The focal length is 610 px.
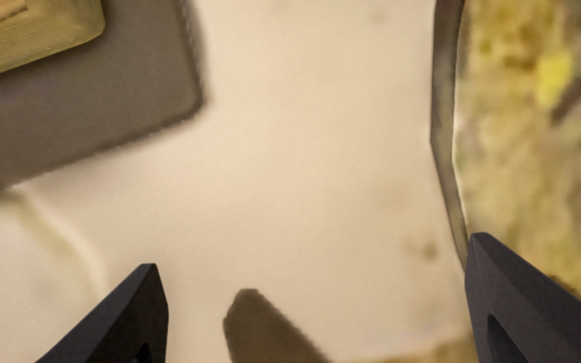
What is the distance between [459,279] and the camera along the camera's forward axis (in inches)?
5.45

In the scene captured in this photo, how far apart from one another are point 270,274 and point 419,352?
38 mm

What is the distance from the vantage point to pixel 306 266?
0.139 metres

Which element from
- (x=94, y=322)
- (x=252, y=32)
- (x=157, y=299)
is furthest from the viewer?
(x=252, y=32)

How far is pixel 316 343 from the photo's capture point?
0.459 feet

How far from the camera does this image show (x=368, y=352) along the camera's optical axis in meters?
0.140

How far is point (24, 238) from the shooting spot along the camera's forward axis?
140 millimetres

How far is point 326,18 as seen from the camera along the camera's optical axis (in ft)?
0.446

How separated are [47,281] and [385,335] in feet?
0.259

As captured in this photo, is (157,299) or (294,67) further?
(294,67)

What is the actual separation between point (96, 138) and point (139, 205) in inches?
0.71

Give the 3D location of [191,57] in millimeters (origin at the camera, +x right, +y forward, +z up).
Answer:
(-22, 137, 28)

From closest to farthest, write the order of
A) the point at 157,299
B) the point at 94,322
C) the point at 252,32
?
the point at 94,322 < the point at 157,299 < the point at 252,32

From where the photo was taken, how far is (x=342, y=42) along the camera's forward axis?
13.6 cm

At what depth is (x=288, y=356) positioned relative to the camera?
140 millimetres

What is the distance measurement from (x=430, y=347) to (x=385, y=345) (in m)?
0.010

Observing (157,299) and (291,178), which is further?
(291,178)

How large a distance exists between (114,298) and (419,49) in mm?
84

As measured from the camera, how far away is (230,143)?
138 millimetres

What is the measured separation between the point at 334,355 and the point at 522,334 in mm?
60

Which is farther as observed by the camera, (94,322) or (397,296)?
(397,296)

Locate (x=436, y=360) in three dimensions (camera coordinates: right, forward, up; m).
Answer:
(0.034, 0.140, -0.041)

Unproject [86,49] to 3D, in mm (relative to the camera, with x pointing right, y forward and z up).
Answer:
(-46, 138, 30)
